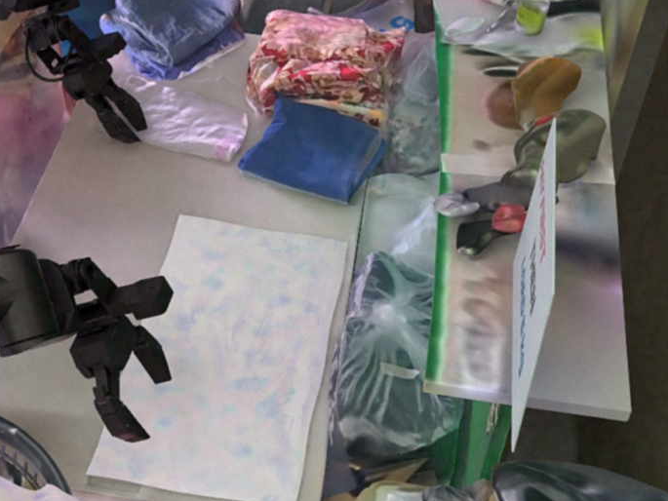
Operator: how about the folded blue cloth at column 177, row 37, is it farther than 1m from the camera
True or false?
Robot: True.
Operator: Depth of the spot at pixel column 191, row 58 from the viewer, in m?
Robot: 2.48
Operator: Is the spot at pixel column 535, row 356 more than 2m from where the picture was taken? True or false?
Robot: False.
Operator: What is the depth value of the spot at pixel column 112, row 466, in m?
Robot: 1.76
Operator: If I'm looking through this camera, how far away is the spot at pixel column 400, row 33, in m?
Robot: 2.48
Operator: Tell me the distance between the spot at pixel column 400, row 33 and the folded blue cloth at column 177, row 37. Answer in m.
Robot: 0.47
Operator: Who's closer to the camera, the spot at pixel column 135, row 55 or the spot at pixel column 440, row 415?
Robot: spot at pixel column 440, row 415
